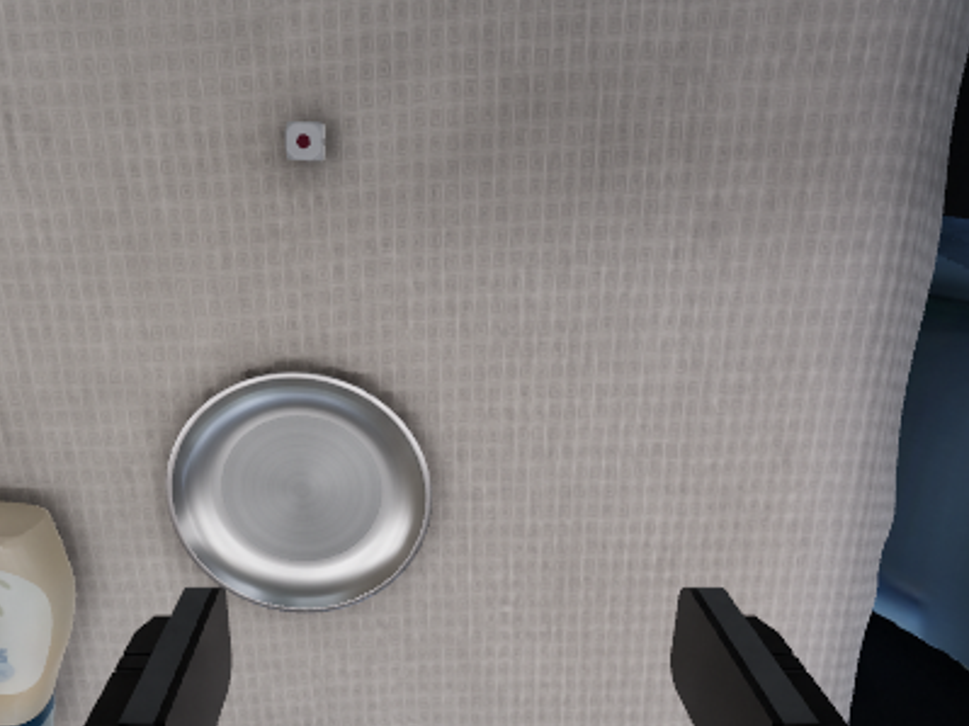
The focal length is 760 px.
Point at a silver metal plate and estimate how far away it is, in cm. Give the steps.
Pixel: (348, 489)
Opposite edges: (165, 492), (432, 492)
Size in the image = 432 - 165 = 267 px
True size: about 14.0 cm
Depth = focal length * true size / size in the image = 760 * 14.0 / 267 = 39.9 cm
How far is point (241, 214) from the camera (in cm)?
36.4
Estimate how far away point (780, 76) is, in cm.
34.2
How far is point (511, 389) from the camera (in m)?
0.391
